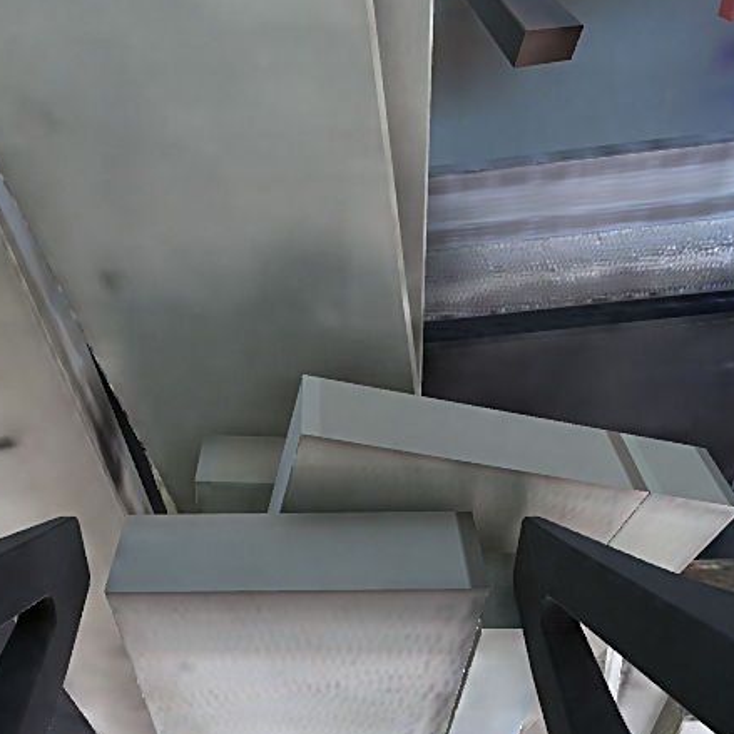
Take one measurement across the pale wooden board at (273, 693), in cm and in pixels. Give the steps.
Real span ≈ 6.1 cm
Opposite edges: (142, 693), (456, 693)
Span in pixels = 456 - 142 = 314 px
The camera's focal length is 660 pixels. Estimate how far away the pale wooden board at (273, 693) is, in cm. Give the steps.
Distance from the camera = focal length · real span / span in pixels = 660 · 6.1 / 314 = 12.8 cm
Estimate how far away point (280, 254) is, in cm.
11.5
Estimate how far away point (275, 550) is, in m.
0.11
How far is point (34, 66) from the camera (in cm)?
9.5
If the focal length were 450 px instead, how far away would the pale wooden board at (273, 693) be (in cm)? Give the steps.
Distance from the camera = focal length · real span / span in pixels = 450 · 6.1 / 314 = 8.7 cm
